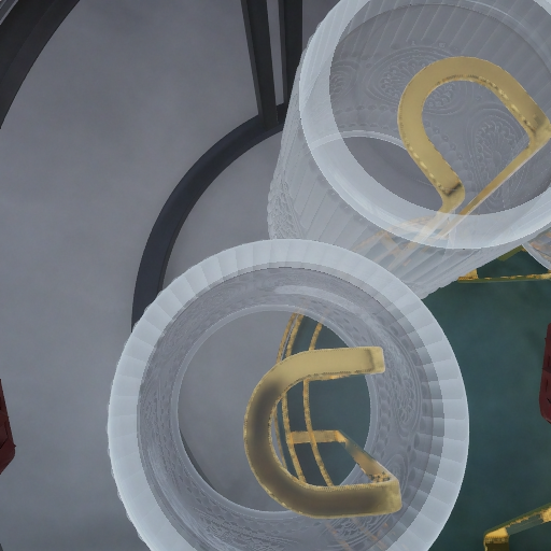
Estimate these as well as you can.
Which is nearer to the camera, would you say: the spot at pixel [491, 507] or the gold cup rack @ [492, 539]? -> The gold cup rack @ [492, 539] is closer to the camera.
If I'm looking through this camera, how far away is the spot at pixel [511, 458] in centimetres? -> The depth is 23.0 centimetres.
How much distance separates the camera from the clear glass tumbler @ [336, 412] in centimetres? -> Looks like 8.2 centimetres.
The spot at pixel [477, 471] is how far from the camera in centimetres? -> Approximately 23.0 centimetres.
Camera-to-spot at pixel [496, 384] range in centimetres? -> The camera is 24.0 centimetres from the spot at pixel [496, 384].
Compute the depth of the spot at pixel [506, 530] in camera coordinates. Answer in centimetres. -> About 17.9 centimetres from the camera.
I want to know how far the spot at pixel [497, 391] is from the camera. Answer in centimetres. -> About 23.9 centimetres.
